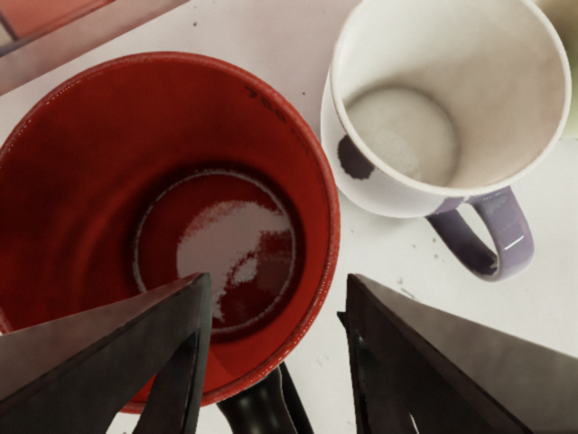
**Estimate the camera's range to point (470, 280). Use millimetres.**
approx. 237 millimetres

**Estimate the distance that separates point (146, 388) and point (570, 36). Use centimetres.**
approx. 20 centimetres

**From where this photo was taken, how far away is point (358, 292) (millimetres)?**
approx. 88 millimetres

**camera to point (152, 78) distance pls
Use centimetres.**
approx. 14 centimetres

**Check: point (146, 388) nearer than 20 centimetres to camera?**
yes

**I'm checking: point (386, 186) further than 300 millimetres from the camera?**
no

